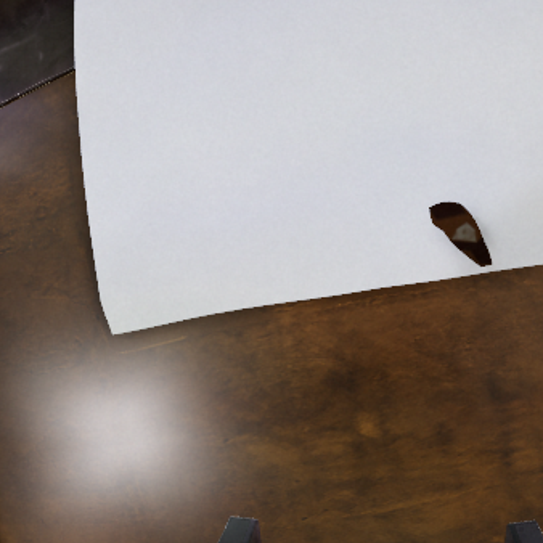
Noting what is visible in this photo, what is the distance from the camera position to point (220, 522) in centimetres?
24.1

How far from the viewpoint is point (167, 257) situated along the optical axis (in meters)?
0.229

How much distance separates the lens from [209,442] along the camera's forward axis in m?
0.238

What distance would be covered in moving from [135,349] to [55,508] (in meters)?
0.112

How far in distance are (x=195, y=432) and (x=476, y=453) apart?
0.132 meters

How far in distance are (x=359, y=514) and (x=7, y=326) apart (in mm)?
203

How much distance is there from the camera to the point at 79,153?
0.788ft

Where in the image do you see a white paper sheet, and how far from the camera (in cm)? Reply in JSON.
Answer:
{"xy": [272, 21], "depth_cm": 21.6}

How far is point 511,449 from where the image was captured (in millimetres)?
212

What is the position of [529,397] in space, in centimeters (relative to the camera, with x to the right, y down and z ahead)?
(11.4, 5.5, 20.9)

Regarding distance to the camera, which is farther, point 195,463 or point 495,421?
point 195,463

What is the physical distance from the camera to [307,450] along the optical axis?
9.03 inches

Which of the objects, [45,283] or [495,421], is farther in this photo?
[45,283]

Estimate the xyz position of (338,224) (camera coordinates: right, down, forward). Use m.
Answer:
(0.027, -0.020, 0.216)

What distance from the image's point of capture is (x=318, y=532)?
232 millimetres

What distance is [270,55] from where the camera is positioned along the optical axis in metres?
0.217

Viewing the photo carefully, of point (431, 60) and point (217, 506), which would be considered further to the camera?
point (217, 506)

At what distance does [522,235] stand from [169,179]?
0.503ft
